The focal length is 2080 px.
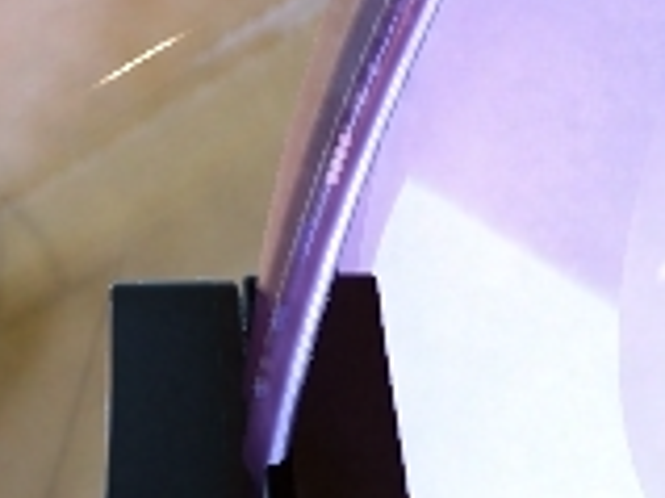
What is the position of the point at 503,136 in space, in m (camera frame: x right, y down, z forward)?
(0.010, -0.006, 0.119)

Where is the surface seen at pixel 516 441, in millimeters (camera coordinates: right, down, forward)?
(12, 12, 135)

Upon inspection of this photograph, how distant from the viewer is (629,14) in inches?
4.62

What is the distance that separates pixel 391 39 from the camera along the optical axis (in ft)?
0.277

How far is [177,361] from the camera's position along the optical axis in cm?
10.2

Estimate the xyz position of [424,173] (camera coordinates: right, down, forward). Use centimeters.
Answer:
(0.5, -0.4, 11.8)

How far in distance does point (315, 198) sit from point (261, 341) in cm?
1.1

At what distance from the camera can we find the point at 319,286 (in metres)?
0.090

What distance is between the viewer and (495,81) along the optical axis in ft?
0.380

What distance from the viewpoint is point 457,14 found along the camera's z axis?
0.112 metres

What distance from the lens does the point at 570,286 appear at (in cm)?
12.9

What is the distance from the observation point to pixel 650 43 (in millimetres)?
119

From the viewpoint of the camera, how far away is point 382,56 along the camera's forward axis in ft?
0.278
